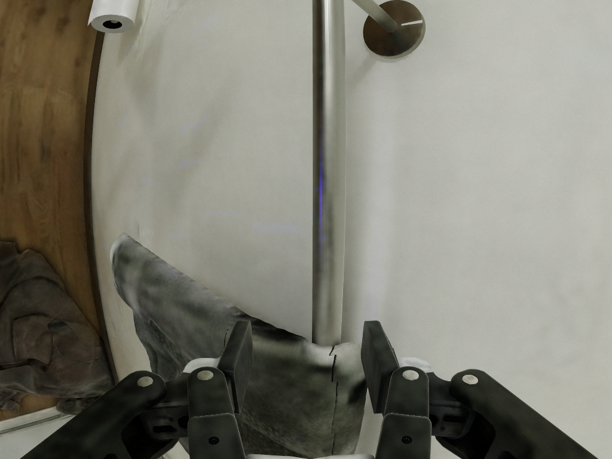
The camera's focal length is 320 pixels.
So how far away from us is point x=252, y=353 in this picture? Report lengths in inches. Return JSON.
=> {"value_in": 5.1}
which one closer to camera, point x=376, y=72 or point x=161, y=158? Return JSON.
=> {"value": "point x=376, y=72"}
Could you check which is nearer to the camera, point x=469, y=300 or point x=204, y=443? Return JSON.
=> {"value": "point x=204, y=443"}
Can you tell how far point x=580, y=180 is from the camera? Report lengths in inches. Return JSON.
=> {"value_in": 6.1}
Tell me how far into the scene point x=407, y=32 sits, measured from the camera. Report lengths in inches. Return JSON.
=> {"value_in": 8.3}
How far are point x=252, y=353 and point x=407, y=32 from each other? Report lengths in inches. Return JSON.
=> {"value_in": 9.8}
